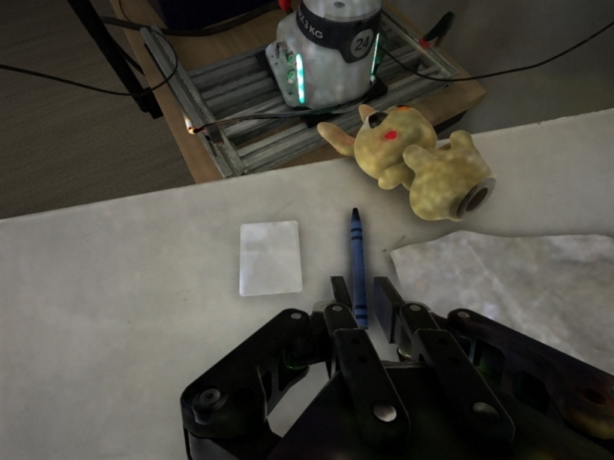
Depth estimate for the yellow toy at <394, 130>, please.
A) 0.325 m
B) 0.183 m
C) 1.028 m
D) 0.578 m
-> B
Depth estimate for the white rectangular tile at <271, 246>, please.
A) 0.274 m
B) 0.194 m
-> B
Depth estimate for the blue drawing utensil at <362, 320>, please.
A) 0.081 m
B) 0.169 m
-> B
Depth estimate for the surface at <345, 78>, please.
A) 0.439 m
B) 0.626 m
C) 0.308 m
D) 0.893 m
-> A
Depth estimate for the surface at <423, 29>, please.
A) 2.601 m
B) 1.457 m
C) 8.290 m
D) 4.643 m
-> B
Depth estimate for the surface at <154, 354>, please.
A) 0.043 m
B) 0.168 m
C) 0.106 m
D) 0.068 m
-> B
